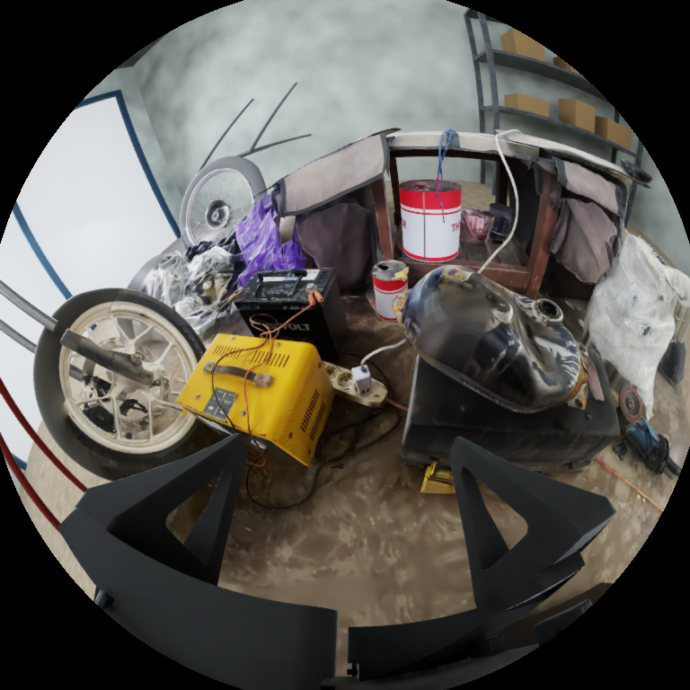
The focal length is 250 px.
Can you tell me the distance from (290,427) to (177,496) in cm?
40.8

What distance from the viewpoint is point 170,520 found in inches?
18.64

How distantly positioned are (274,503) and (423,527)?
1.155 feet

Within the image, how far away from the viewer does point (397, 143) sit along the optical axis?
1.496 feet

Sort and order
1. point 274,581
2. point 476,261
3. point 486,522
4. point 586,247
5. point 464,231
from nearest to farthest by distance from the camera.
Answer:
point 486,522
point 274,581
point 586,247
point 476,261
point 464,231

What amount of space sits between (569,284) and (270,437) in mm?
1094

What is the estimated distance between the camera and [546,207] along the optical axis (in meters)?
0.449

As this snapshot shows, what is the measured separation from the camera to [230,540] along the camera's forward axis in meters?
0.440

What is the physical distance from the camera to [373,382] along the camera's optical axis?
636mm

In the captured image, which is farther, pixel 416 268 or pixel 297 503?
pixel 416 268

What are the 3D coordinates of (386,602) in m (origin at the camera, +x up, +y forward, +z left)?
(-0.536, 0.309, -0.087)

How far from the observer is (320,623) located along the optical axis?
21 millimetres

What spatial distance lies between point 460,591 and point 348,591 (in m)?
0.240

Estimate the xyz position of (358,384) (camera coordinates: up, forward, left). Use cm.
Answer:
(-9.2, 57.6, -3.3)

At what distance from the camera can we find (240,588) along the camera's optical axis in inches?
13.76

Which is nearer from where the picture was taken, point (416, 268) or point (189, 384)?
point (189, 384)

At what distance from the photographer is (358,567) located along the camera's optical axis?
0.377 m

